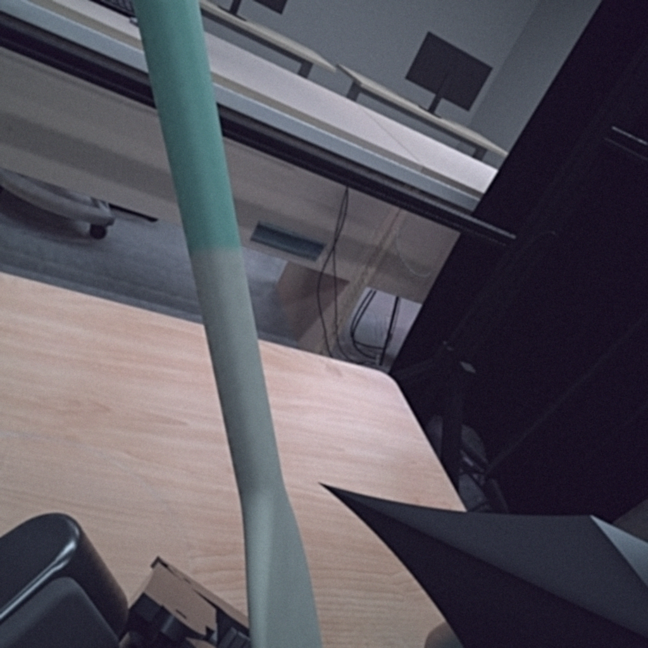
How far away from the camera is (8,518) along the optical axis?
42.0 cm

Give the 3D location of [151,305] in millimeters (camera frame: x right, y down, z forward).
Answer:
(-533, -56, 1919)

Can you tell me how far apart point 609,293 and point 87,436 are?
161.8 centimetres

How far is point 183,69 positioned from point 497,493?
181.0 centimetres

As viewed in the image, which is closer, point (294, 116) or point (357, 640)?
point (357, 640)

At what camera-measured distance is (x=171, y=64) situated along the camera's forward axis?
86 millimetres

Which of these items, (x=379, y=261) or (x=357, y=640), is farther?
(x=379, y=261)

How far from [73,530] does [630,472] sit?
5.224 ft

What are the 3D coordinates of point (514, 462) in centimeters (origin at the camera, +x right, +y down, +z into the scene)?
(54.1, 39.4, 176.7)

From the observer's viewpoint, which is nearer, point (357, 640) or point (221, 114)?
point (357, 640)

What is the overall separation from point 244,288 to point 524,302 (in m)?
1.82

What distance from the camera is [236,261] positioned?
92mm

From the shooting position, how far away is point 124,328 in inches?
26.38

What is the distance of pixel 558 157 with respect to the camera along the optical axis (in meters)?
1.58

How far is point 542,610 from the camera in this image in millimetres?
17

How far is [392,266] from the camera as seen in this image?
1904 millimetres

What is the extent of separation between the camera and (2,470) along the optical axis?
17.71 inches
